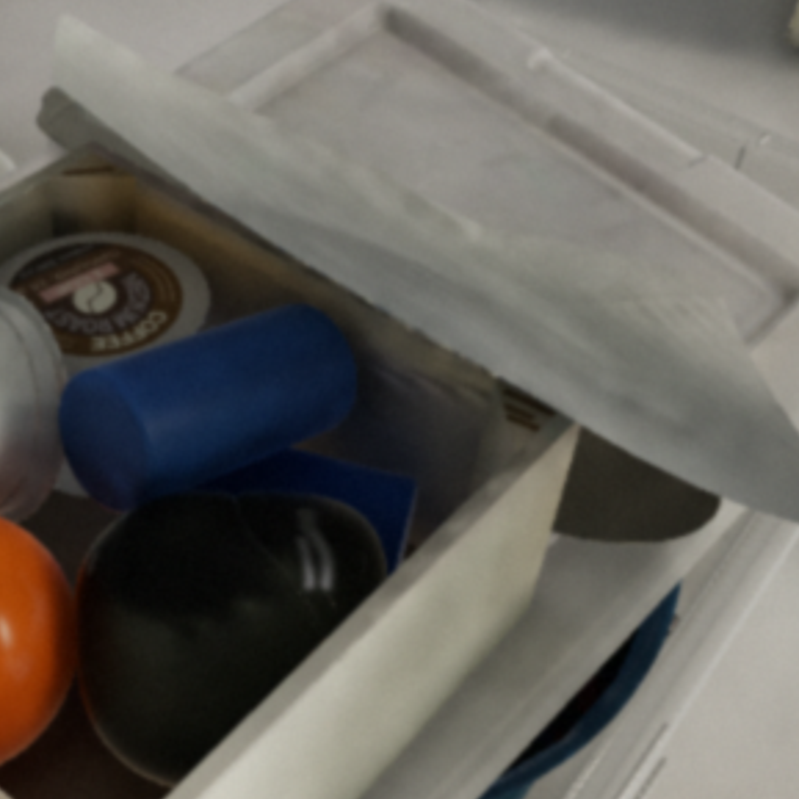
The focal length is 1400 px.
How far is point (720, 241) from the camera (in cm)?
39.8
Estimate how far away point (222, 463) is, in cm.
27.2
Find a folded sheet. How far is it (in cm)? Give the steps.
Position in the image: (573, 308)
Edges: (52, 58), (795, 429)
Span in pixels = √((795 - 52)² + (429 - 58)²) = 830 px
Actual span ≈ 17.7 cm
Distance from the camera = focal length × actual span / span in pixels = 1400 × 17.7 / 830 = 29.9 cm
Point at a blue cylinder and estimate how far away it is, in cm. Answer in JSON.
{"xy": [114, 416], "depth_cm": 26.0}
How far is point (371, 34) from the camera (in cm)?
44.7
